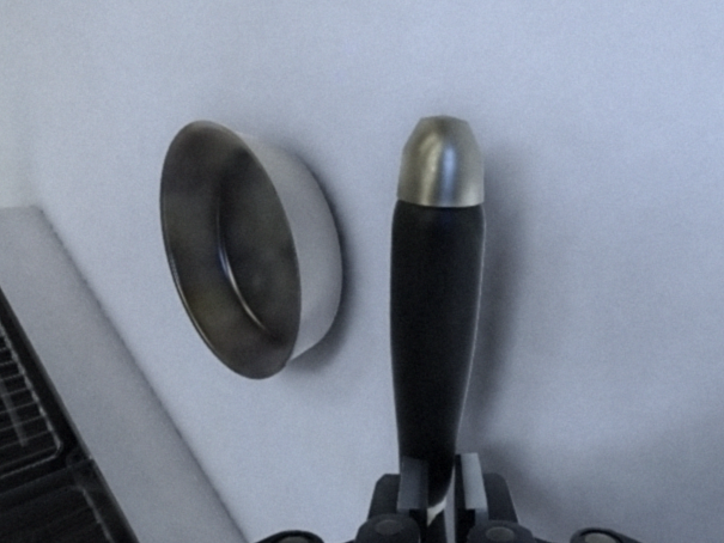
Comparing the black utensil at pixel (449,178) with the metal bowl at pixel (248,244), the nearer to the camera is the black utensil.
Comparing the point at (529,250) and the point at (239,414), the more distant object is the point at (239,414).
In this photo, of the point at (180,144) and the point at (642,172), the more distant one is the point at (180,144).
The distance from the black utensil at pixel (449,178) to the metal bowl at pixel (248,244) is 14.0cm.
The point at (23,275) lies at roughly 39.8cm from the camera.
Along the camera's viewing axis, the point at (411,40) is 14.3cm out.
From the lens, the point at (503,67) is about 12.3cm away.
